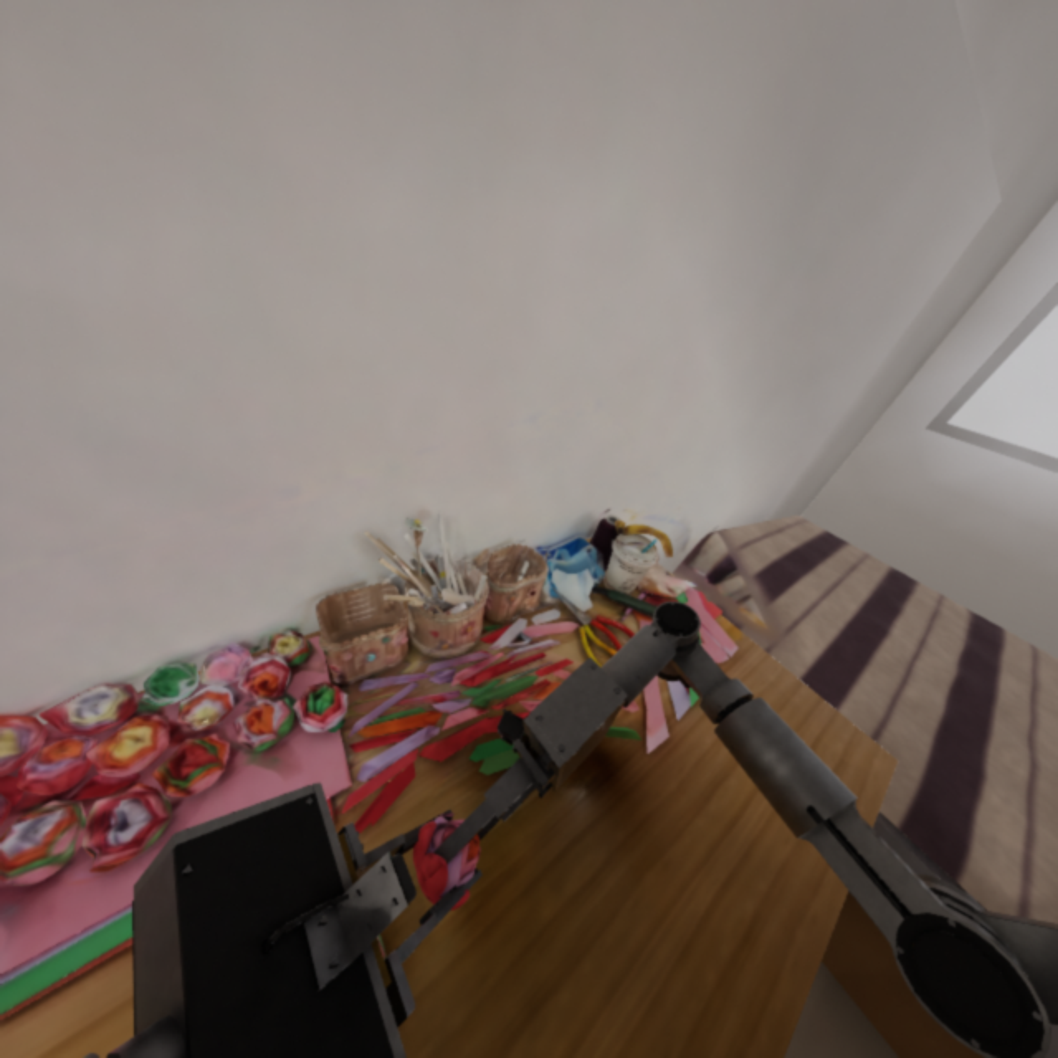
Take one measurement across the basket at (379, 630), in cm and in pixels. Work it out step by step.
Physical size ≈ 12.3 cm
Edge pixels: (348, 590), (380, 672)
Size in the image = √((380 − 348)² + (672 − 590)²) = 88 px
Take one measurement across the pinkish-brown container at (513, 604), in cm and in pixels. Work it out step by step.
Physical size ≈ 13.3 cm
Edge pixels: (514, 619), (519, 544)
Size in the image = √((519 − 514)² + (619 − 544)²) = 75 px
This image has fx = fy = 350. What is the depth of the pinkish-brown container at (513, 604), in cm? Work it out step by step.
Depth = focal length × physical size / size in the image = 350 × 13.3 / 75 = 62.1 cm
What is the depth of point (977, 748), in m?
0.852
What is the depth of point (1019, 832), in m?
0.713
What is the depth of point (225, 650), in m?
0.419
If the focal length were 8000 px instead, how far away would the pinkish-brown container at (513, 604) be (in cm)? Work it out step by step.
Depth = focal length × physical size / size in the image = 8000 × 13.3 / 75 = 1418.7 cm
